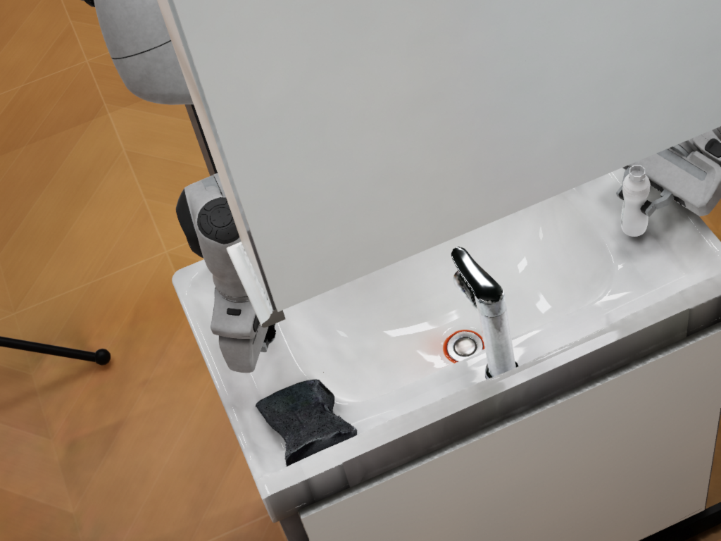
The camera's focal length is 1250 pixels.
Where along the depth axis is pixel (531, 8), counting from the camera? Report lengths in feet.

4.1 ft.

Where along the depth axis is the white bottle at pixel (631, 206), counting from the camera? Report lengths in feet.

6.4 ft.

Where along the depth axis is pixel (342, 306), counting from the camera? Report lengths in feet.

6.9 ft.

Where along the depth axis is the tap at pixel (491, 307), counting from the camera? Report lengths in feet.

5.7 ft.

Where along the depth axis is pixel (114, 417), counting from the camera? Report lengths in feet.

9.4 ft.

